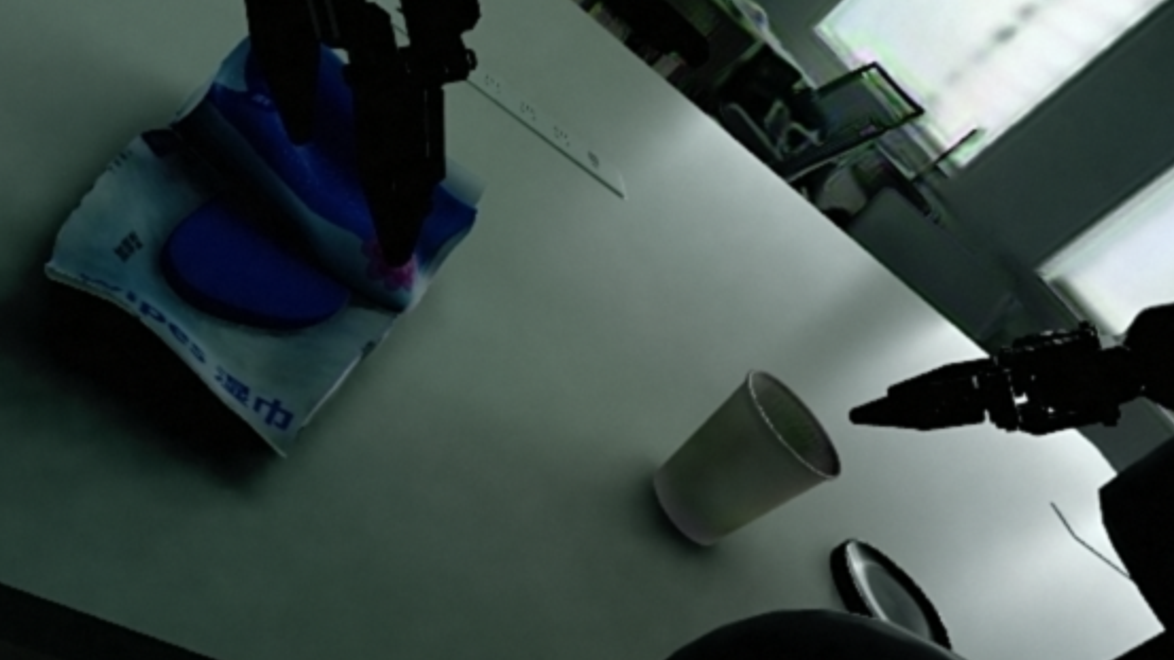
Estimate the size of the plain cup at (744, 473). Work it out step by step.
Real size ≈ 10.5 cm
Edge pixels: (684, 534), (809, 409)
Size in the image = √((809 − 684)² + (534 − 409)²) = 177 px
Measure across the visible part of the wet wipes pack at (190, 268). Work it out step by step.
Real size ≈ 12.4 cm
Edge pixels: (91, 187), (339, 390)
Size in the image = √((339 − 91)² + (390 − 187)²) = 320 px
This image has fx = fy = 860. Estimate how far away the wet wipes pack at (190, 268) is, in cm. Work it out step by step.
Distance from the camera = focal length × real size / size in the image = 860 × 12.4 / 320 = 33.3 cm
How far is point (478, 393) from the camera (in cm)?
44.8
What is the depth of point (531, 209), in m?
0.665
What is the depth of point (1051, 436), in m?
1.653
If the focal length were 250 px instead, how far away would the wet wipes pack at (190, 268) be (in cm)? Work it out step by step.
Distance from the camera = focal length × real size / size in the image = 250 × 12.4 / 320 = 9.7 cm
